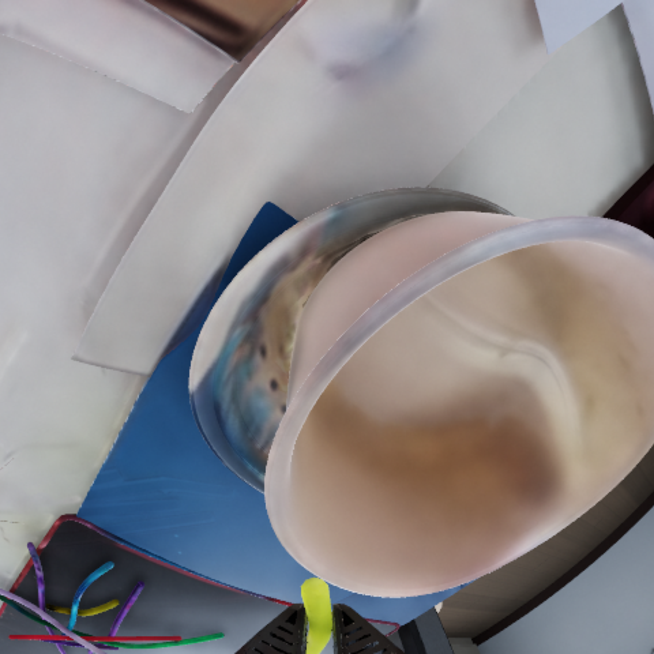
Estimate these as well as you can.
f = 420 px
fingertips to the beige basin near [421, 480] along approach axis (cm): 10.9
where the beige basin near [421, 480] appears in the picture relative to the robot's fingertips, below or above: above
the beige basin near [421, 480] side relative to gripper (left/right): right
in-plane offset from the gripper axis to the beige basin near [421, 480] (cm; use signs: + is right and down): [5.5, 4.7]
